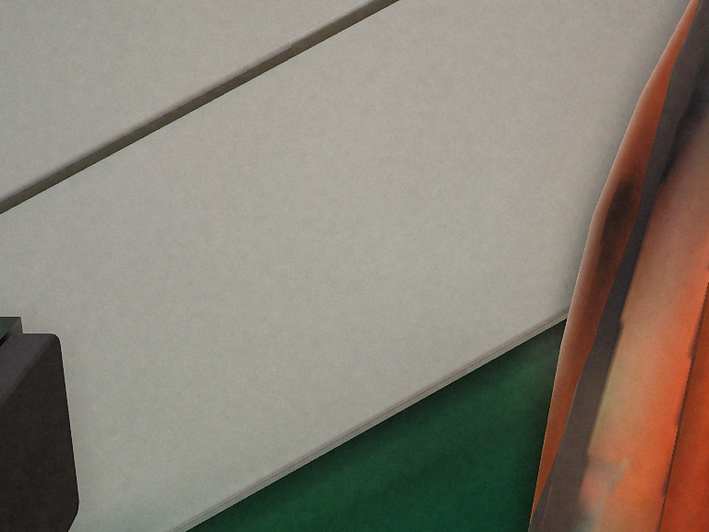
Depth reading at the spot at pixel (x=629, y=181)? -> 10 centimeters
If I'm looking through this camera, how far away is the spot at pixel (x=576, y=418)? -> 9 centimeters
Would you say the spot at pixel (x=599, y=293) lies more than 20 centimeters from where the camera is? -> no
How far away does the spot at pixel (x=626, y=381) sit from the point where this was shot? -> 9 centimeters
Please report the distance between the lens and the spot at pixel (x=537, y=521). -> 9 centimeters
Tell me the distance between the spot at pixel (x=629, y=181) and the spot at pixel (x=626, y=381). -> 2 centimeters
